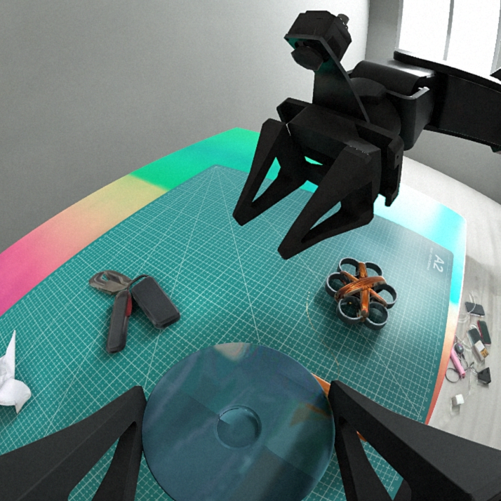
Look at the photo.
What's the along-axis gap between the gripper tips and the black car keys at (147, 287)? -> 18.1 centimetres.
In this picture, the grey ring spool at (365, 287) is left of the gripper or right? -> Right.
How far does the hand need to go straight ahead to be even with the grey ring spool at (365, 287)? -> 15.9 centimetres.
Is it a move to the right to line the TCP up with the black car keys? (Y/N) -> N.
